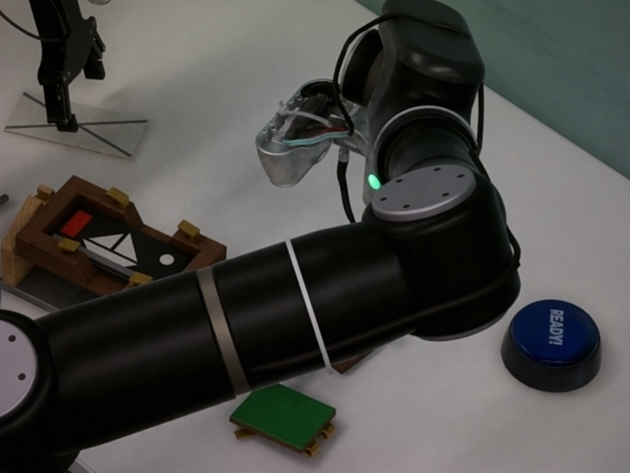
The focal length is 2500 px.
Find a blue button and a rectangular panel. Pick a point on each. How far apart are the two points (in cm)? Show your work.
Blue button: at (560, 332), depth ≈ 215.4 cm
Rectangular panel: at (285, 411), depth ≈ 210.3 cm
Gap across the image ≈ 24.5 cm
Depth gap = 215.4 − 210.3 = 5.1 cm
Straight-line distance = √(gap across the image² + depth gap²) = √(24.5² + 5.1²) = 25.0 cm
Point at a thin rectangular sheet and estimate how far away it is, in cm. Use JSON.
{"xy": [111, 141], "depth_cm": 234.0}
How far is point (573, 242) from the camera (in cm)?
228.3
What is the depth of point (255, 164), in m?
2.333
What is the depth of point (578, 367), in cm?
214.2
